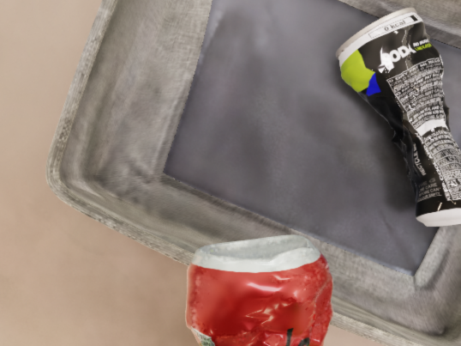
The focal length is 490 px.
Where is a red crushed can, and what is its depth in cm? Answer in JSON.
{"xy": [233, 316], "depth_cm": 16.5}
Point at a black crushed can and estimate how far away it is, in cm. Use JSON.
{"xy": [450, 193], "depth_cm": 27.9}
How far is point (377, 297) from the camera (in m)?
0.344
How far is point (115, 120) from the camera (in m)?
0.320
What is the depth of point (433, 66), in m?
0.292
